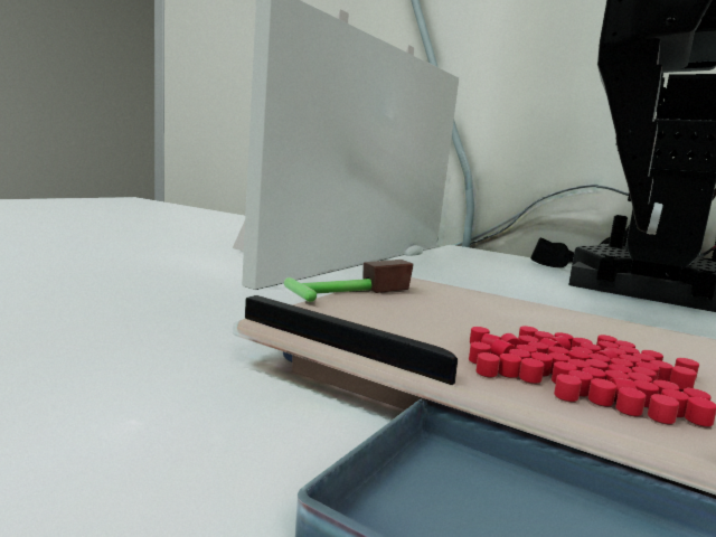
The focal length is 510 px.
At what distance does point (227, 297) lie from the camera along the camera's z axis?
261mm

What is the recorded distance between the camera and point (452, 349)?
160 millimetres

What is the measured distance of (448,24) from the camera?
0.503 m

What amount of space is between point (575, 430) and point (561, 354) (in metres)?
0.035

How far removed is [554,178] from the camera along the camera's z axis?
46.9cm

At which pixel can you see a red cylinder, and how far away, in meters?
(659, 405), 0.119 meters

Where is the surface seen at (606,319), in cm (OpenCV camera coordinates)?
(10.3, 2.1, 21.0)

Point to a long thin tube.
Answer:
(461, 154)

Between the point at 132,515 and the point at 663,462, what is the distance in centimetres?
10.9

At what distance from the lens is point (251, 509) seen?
10.7 centimetres

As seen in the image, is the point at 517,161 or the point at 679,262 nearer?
the point at 679,262

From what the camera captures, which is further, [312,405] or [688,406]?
[312,405]

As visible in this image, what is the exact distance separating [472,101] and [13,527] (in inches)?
19.19

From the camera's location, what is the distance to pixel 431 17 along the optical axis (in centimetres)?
51.1

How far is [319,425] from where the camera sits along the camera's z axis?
5.62 inches

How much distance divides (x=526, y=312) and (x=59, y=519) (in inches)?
6.71

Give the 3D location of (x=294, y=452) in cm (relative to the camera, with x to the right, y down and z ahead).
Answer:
(-1.6, 4.6, 12.9)

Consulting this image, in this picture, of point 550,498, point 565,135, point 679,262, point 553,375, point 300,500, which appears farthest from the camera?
point 565,135

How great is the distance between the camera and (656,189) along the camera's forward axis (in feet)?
0.975
